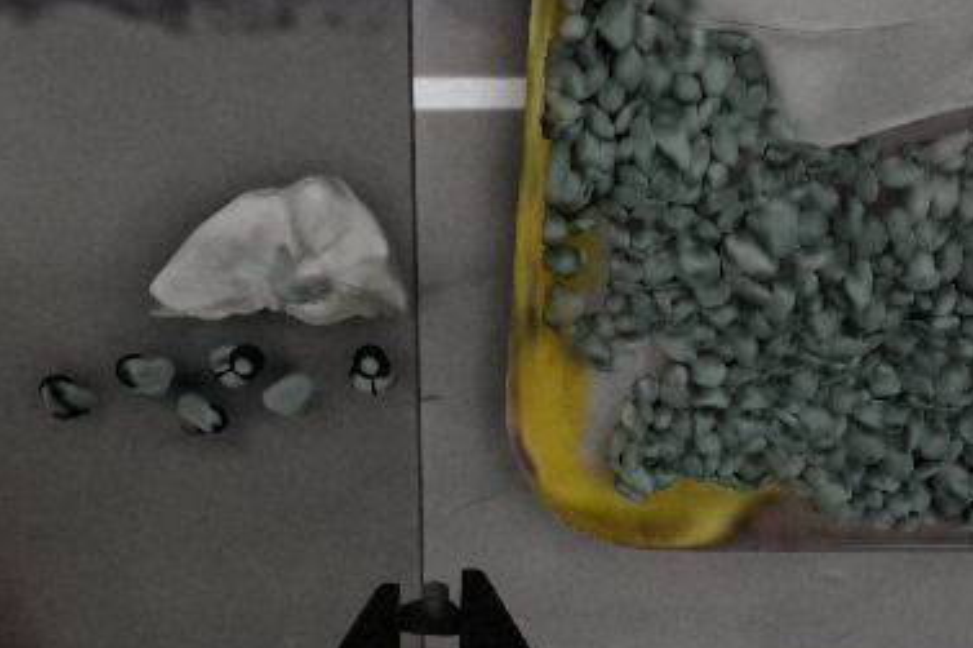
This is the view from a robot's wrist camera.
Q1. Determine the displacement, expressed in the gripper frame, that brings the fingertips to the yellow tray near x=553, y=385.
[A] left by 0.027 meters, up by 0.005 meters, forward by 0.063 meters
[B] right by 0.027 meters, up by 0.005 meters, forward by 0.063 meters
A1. B

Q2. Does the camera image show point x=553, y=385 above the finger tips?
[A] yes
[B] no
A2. A

